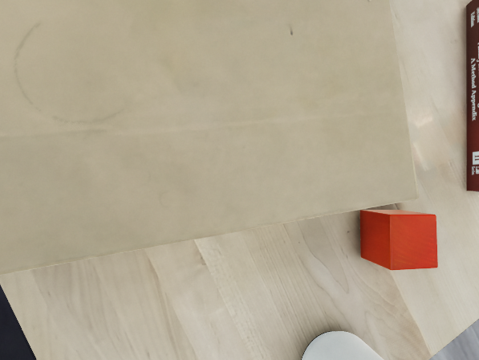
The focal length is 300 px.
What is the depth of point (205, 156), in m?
0.206
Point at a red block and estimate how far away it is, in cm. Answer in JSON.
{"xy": [403, 239], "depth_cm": 28.0}
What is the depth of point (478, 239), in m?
0.362
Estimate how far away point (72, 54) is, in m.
0.191
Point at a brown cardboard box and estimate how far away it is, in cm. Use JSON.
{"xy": [141, 55], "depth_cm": 20.2}
